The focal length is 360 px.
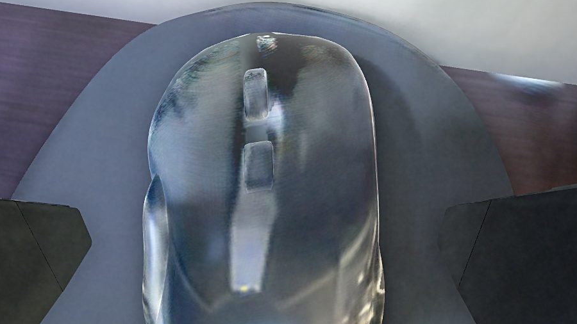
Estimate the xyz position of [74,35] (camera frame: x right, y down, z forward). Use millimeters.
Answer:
(-84, -50, 147)

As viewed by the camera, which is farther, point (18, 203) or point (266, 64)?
point (266, 64)

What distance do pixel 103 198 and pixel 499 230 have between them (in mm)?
118

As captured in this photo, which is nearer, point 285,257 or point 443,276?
point 285,257

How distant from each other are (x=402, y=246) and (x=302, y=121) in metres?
0.057

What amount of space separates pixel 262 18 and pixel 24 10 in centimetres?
9.7

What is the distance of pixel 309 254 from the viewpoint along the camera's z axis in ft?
0.267

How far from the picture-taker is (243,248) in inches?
3.19

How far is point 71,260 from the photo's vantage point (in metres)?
0.083

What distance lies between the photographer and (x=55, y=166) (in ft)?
0.424

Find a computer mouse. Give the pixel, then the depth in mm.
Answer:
(267,177), 87 mm

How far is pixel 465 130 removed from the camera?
0.129 m

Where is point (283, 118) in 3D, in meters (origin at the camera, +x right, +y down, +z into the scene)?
(-0.001, -0.011, 0.096)

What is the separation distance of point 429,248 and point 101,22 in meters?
0.151

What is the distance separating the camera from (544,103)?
13.4 cm

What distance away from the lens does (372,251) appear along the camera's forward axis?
0.089m

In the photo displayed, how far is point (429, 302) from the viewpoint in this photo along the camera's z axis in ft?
0.373

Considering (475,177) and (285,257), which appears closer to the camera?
(285,257)
